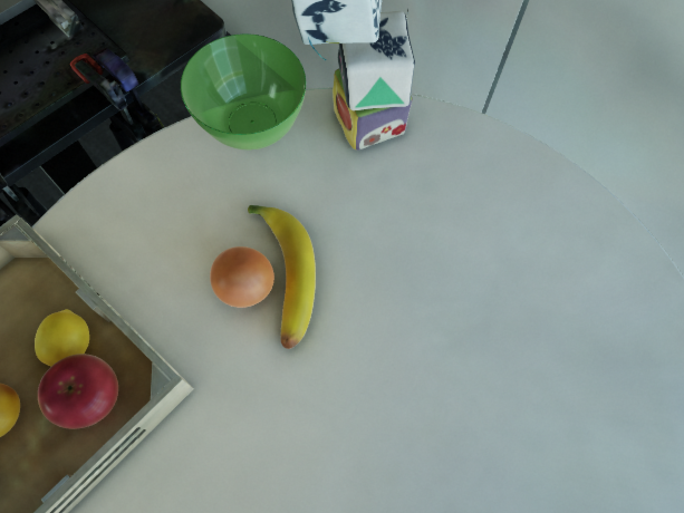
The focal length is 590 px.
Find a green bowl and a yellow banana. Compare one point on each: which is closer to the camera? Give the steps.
Green bowl: at (247, 112), depth ≈ 81.0 cm
Yellow banana: at (290, 248), depth ≈ 69.8 cm
Comparison: 69.8 < 81.0
Answer: yellow banana
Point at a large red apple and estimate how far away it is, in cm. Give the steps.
Position in the image: (86, 396)
Opposite edges: (78, 353), (78, 427)
Size in the image = 427 − 353 = 74 px
Physical size ≈ 7.4 cm
Distance = focal length × physical size ÷ size in the image = 590 × 7.4 ÷ 74 = 59.0 cm
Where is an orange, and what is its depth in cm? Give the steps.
Position in the image: (248, 272)
Opposite edges: (210, 277), (274, 277)
Size in the image = 274 − 210 = 64 px
Physical size ≈ 7.1 cm
Distance = focal length × physical size ÷ size in the image = 590 × 7.1 ÷ 64 = 65.5 cm
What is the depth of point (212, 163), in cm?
78.1
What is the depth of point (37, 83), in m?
0.820
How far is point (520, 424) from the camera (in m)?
0.673
